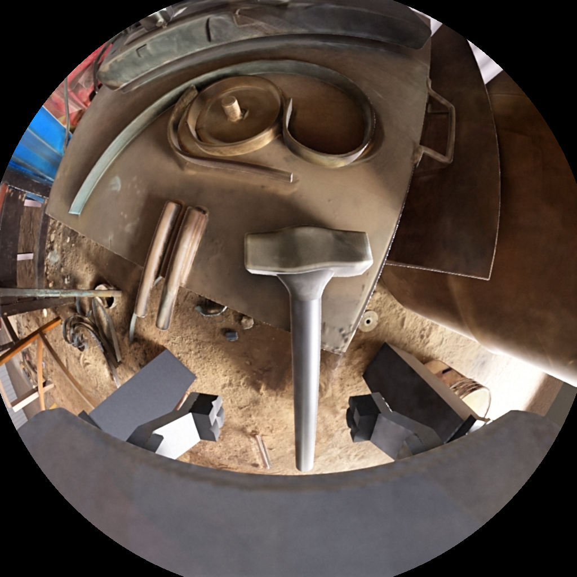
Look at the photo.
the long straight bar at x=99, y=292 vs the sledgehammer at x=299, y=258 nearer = sledgehammer
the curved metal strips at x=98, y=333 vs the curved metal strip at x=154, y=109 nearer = curved metal strip
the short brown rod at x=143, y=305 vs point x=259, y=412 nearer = short brown rod at x=143, y=305
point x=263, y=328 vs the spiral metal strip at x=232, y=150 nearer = spiral metal strip at x=232, y=150
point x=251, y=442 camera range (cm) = 68.4
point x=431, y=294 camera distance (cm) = 35.3
